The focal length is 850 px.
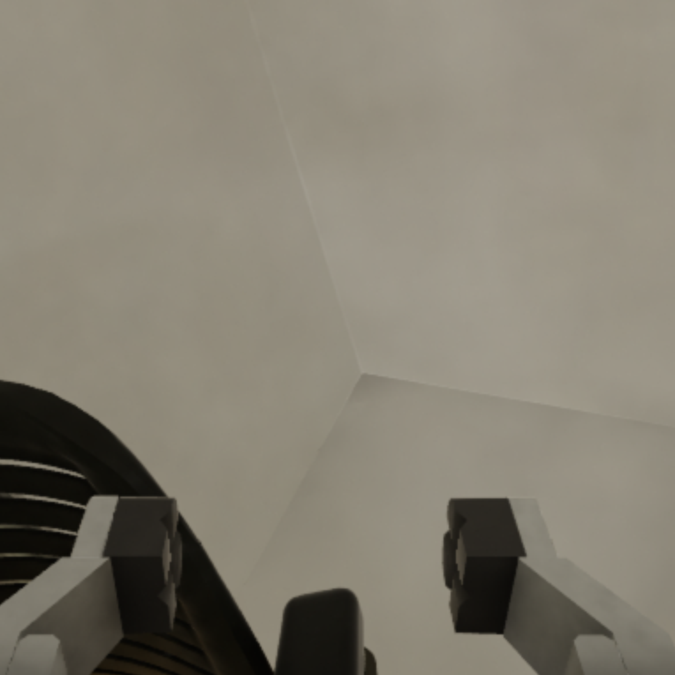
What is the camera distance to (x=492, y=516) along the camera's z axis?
14.1cm

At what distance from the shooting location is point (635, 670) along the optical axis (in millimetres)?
111

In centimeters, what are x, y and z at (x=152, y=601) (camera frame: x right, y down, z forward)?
(-3.0, 4.3, 13.5)

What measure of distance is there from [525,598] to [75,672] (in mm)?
72

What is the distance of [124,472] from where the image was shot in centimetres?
44.3

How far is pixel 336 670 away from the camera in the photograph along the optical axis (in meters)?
0.461

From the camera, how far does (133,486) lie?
0.444 metres

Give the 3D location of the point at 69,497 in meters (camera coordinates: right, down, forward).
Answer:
(-0.157, 0.094, 0.487)

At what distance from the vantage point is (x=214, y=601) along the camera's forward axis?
1.541 feet

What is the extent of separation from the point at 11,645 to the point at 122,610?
2.6 cm

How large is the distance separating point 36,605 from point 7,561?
0.475 metres

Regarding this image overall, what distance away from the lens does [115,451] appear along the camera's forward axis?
1.465 ft

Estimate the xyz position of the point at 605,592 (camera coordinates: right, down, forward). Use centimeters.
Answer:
(4.0, 3.8, 12.5)

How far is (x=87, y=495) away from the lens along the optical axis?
477 millimetres

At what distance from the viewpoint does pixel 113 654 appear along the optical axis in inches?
23.18
